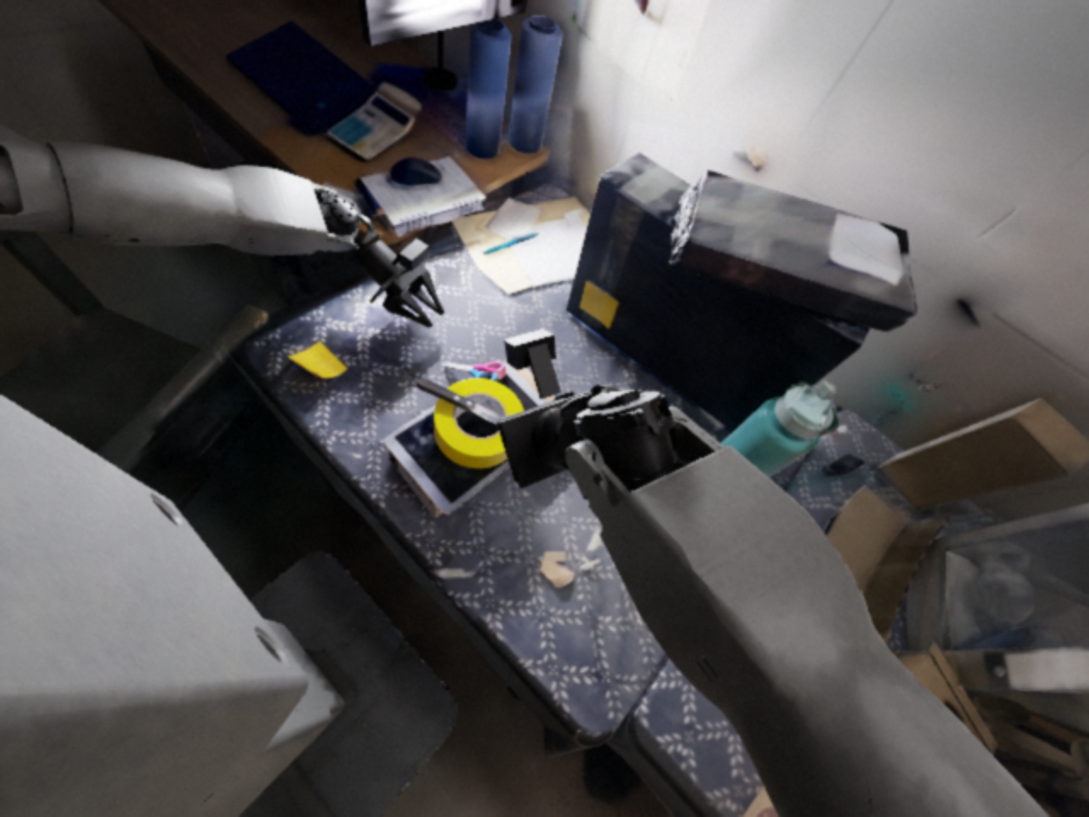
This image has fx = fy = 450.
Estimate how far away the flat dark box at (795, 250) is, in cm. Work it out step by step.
Physical size ~ 30.9 cm
Edge pixels: (677, 214), (913, 286)
Size in the image = sqrt((913 - 677)**2 + (286 - 214)**2) = 247 px
Depth = focal length * physical size / size in the image = 450 * 30.9 / 247 = 56.3 cm
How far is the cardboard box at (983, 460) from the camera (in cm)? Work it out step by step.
Physical size ~ 10.9 cm
Edge pixels: (970, 425), (995, 491)
Size in the image = sqrt((995 - 970)**2 + (491 - 425)**2) = 71 px
Depth = focal length * physical size / size in the image = 450 * 10.9 / 71 = 69.1 cm
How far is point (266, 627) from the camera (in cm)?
30.9
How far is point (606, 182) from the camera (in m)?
0.682
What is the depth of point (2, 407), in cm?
20.0
